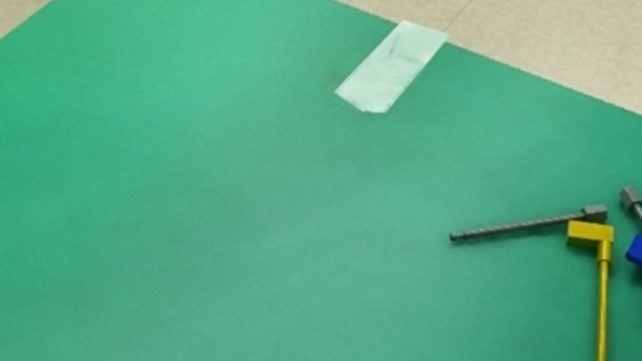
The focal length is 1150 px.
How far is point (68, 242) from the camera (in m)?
0.788
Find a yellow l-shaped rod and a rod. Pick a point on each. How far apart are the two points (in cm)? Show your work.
Yellow l-shaped rod: at (583, 234), depth: about 81.9 cm
Rod: at (591, 211), depth: about 83.3 cm
Gap across the image: about 2.0 cm
Depth gap = 83.3 - 81.9 = 1.4 cm
Total distance = sqrt(gap across the image^2 + depth gap^2) = sqrt(2.0^2 + 1.4^2) = 2.4 cm
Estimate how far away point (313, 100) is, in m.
0.909
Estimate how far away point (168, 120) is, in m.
0.879
